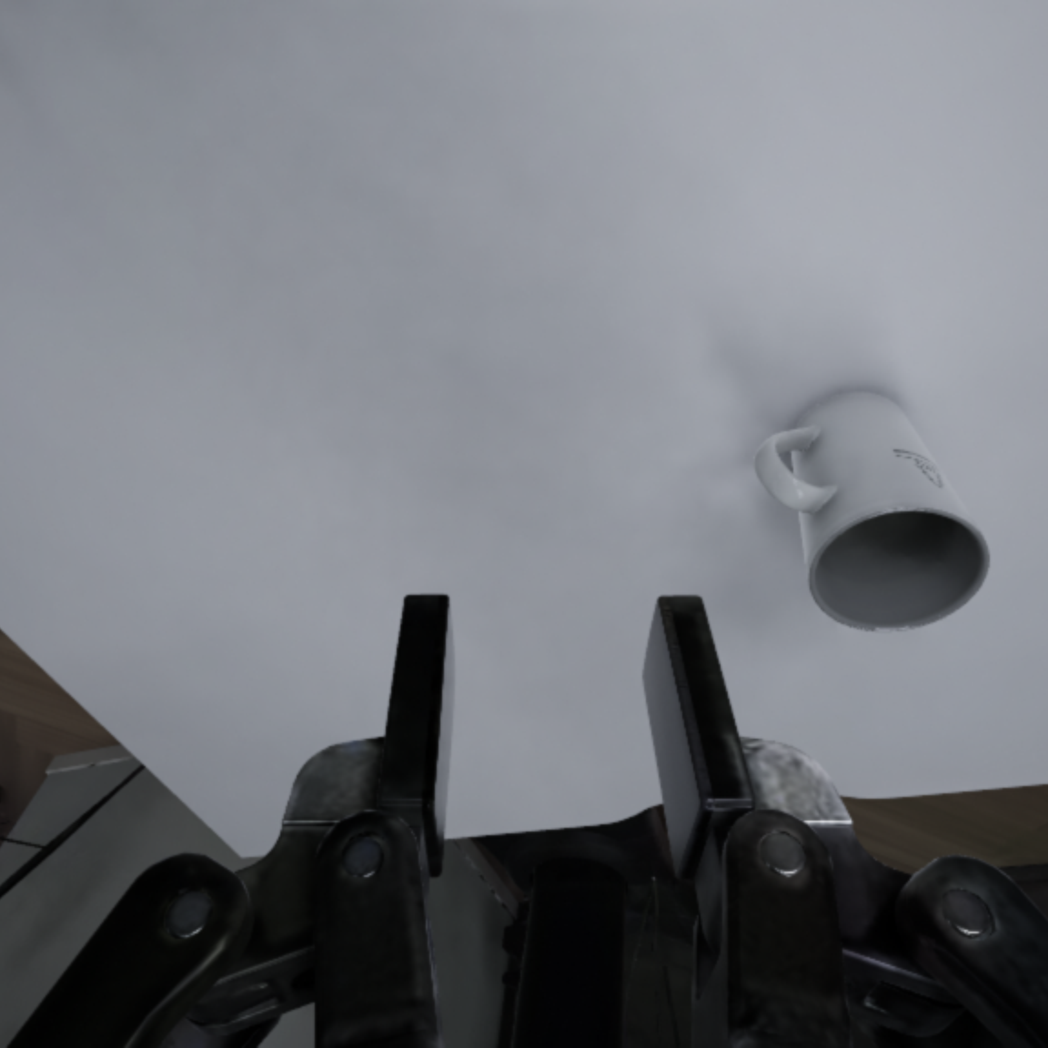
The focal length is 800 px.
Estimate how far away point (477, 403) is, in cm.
52.4
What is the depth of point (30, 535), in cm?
66.2
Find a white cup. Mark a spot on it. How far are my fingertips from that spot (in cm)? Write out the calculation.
Where the fingertips would meet: pixel (552, 628), depth ~ 13.3 cm
White cup: pixel (905, 535), depth ~ 46.2 cm
Forward = object depth - fingertip depth = 46.2 - 13.3 = 32.9 cm
Right of the fingertips ~ 22.3 cm
Down from the fingertips ~ -1.1 cm
Total distance = sqrt(forward**2 + right**2 + down**2) = sqrt(32.9**2 + 22.3**2 + (-1.1)**2) = 39.8 cm
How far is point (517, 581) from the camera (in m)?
0.620
